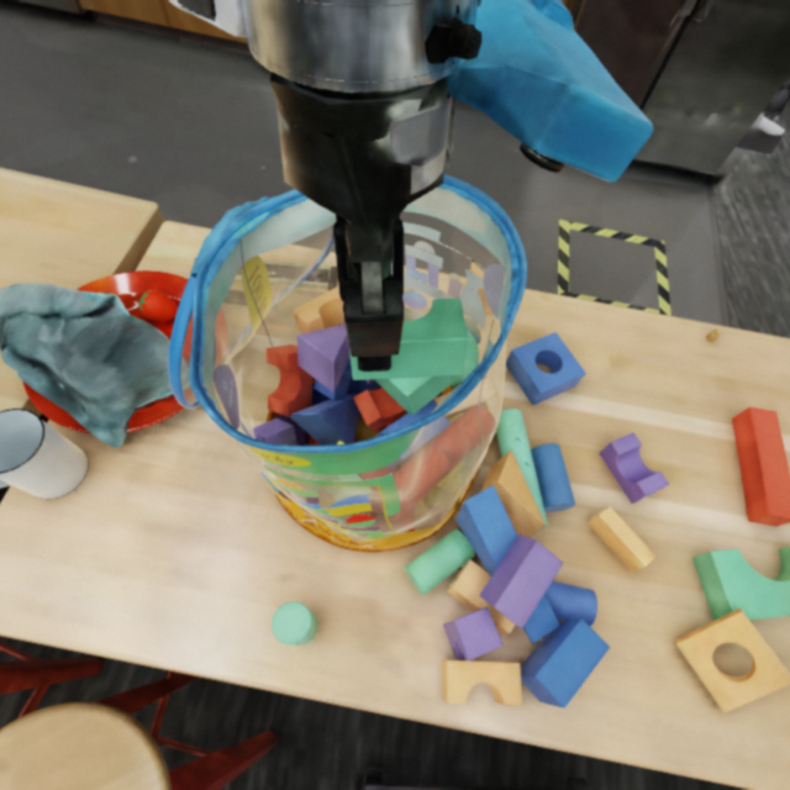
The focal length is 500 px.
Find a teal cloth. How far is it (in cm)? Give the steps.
Position in the image: (62, 346)
Edges: (42, 395), (119, 298)
Size in pixels = sqrt((119 - 42)**2 + (395 - 298)**2) = 124 px
Actual size ~ 15.1 cm
Distance from the camera = focal length * actual size / size in pixels = 500 * 15.1 / 124 = 60.9 cm
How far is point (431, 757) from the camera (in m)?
1.35
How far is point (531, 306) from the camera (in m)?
0.77
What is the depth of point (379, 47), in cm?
15.9
